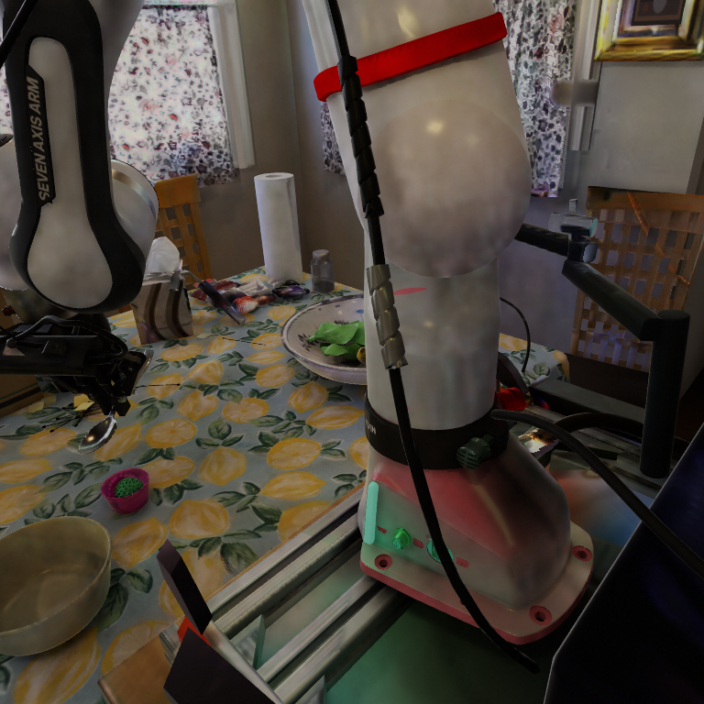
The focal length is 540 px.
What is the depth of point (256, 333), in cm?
117.7
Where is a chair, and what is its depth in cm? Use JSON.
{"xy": [698, 213], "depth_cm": 132.3}
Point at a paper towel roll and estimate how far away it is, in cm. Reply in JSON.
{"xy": [278, 229], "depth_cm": 135.7}
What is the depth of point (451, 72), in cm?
27.5
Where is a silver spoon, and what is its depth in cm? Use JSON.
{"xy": [96, 433], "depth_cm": 70.0}
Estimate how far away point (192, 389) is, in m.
0.965
